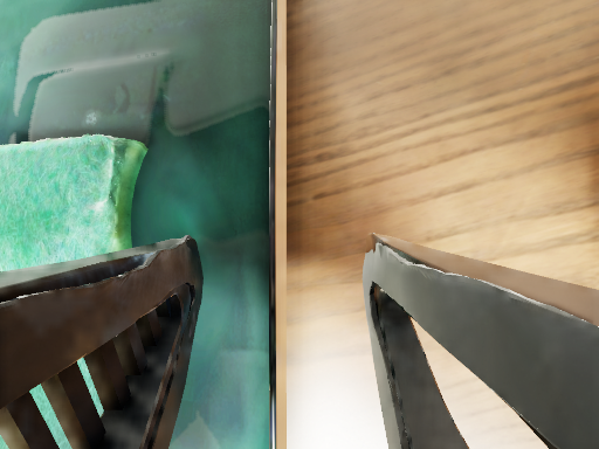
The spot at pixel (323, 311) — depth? 11.8 centimetres
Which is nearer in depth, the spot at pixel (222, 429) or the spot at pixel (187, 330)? the spot at pixel (187, 330)
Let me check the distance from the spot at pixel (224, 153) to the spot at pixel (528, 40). 12.4 centimetres
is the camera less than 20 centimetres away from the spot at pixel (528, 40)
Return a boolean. true
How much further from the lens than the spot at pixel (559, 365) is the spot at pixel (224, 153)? 10.6 centimetres
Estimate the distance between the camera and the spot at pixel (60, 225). 10.8 centimetres
